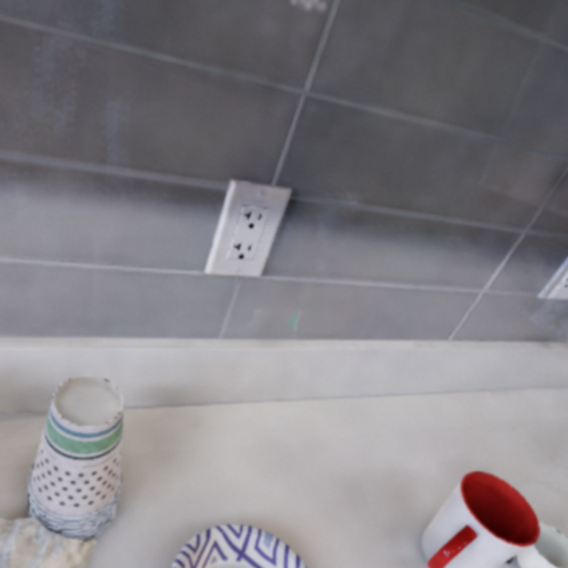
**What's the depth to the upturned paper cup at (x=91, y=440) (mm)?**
393

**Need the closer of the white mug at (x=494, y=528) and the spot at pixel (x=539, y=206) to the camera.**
white mug at (x=494, y=528)

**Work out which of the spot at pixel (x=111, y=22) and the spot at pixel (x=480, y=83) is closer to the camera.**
spot at pixel (x=111, y=22)

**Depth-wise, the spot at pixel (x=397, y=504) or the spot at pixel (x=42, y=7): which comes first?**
spot at pixel (x=42, y=7)

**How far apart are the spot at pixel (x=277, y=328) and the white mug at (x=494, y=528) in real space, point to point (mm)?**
353

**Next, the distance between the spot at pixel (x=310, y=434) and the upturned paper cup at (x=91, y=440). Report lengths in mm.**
366

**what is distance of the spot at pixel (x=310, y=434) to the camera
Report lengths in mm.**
691

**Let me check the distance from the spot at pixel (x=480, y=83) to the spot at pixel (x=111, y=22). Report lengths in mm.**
373

